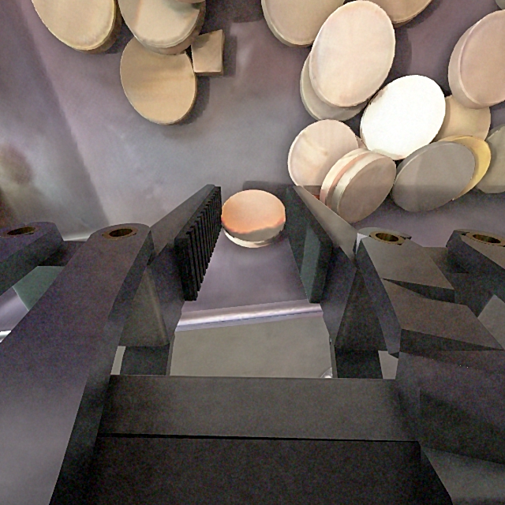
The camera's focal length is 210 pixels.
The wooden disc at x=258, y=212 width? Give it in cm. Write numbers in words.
three centimetres
